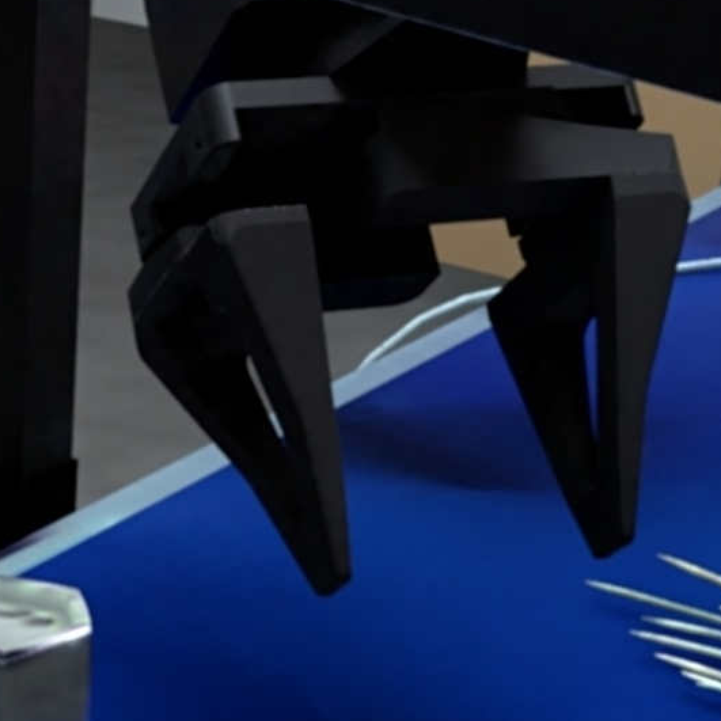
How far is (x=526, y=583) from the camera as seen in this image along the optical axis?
706 mm

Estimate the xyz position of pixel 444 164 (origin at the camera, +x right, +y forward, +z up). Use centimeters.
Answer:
(1.7, 46.8, 4.1)

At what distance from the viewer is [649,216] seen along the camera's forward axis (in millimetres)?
483

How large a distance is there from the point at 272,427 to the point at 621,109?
0.103 m

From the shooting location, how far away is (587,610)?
69.1 centimetres

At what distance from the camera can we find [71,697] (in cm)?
51.9

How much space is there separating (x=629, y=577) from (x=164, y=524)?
15.2cm

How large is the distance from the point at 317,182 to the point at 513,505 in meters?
0.285

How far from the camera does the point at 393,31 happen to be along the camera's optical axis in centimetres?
45.4

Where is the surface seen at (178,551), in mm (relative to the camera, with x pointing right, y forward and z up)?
(-58, 704, -61)

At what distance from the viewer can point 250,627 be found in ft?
2.153

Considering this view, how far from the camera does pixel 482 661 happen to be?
649mm

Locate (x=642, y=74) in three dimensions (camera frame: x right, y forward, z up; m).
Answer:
(0.038, 0.304, 0.038)

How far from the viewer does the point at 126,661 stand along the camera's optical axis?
0.627 metres

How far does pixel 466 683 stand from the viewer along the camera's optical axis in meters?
0.635

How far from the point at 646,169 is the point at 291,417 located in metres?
0.097

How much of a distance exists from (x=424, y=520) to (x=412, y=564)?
3.8cm
